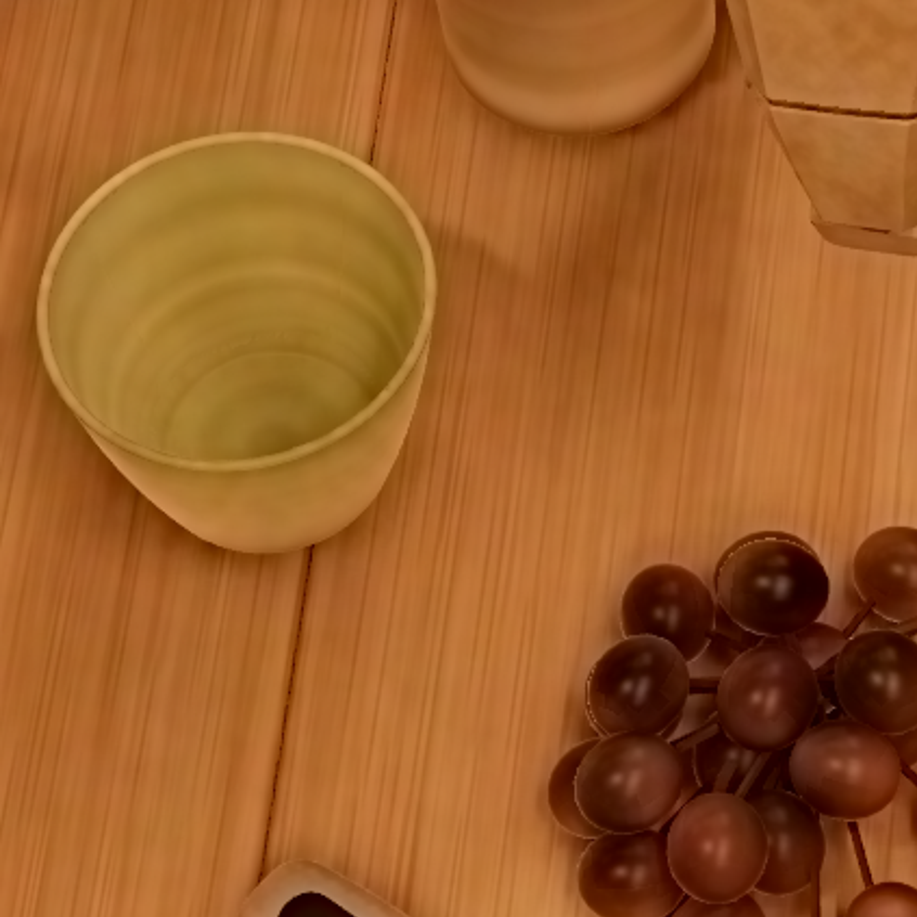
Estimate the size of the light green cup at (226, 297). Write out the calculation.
Real size ≈ 8.3 cm
Edge pixels: (108, 179), (392, 463)
Size in the image = √((392 - 108)² + (463 - 179)²) = 402 px
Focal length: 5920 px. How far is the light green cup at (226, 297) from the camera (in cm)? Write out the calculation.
Depth = focal length · real size / size in the image = 5920 · 8.3 / 402 = 122.2 cm
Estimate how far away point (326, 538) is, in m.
1.249
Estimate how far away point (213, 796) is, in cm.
121.6
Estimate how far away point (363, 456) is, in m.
1.208
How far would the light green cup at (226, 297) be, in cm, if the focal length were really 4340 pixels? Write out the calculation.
Depth = focal length · real size / size in the image = 4340 · 8.3 / 402 = 89.6 cm
